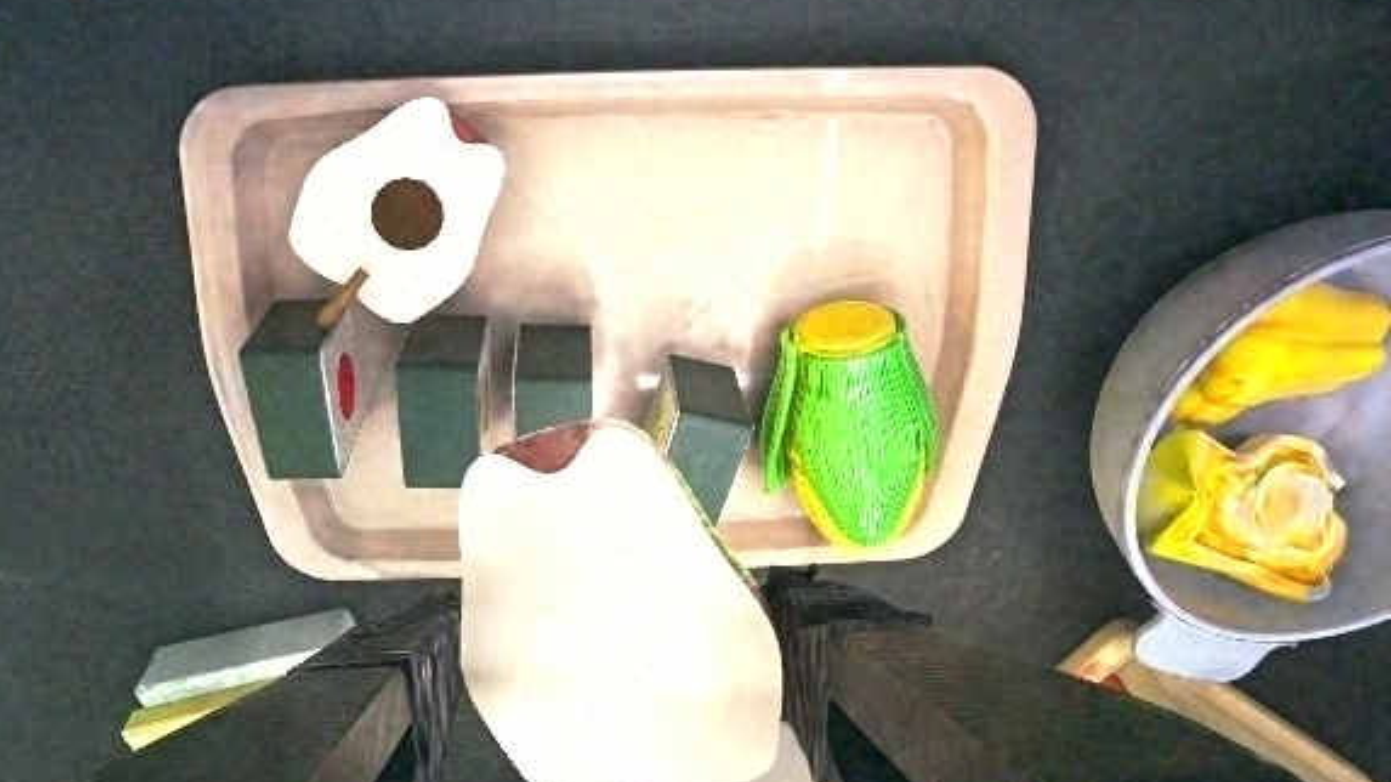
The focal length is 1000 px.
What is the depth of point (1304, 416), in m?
0.310
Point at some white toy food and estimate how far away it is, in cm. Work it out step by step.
Pixel: (401, 227)
Edge pixels: (316, 271), (499, 154)
Size in pixels = sqrt((499 - 316)^2 + (271 - 154)^2) = 217 px
Physical size ≈ 5.4 cm
Distance = focal length * physical size / size in pixels = 1000 * 5.4 / 217 = 24.9 cm
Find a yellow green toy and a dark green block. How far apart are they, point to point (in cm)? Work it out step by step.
Yellow green toy: at (858, 460), depth ≈ 26.4 cm
Dark green block: at (290, 394), depth ≈ 25.4 cm
Offset in the image plane ≈ 14.7 cm
Depth offset = 26.4 - 25.4 = 1.0 cm
Straight-line distance = sqrt(offset in the image plane^2 + depth offset^2) = sqrt(14.7^2 + 1.0^2) = 14.7 cm
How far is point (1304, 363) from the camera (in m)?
0.271
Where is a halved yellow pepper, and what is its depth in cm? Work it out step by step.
Pixel: (1241, 511)
Edge pixels: (1223, 573), (1269, 435)
Size in pixels = sqrt((1269 - 1223)^2 + (573 - 435)^2) = 145 px
Physical size ≈ 4.3 cm
Distance = focal length * physical size / size in pixels = 1000 * 4.3 / 145 = 29.7 cm
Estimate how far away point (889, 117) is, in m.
0.261
